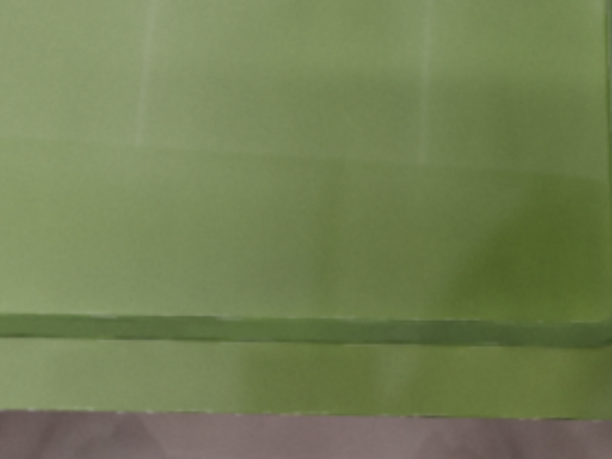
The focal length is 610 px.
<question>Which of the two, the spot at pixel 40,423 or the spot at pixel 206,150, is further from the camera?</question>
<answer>spot at pixel 40,423</answer>
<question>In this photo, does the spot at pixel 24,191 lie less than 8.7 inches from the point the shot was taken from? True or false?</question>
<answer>true</answer>
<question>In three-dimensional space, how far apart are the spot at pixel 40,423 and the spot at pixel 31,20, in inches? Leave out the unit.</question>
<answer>4.2</answer>
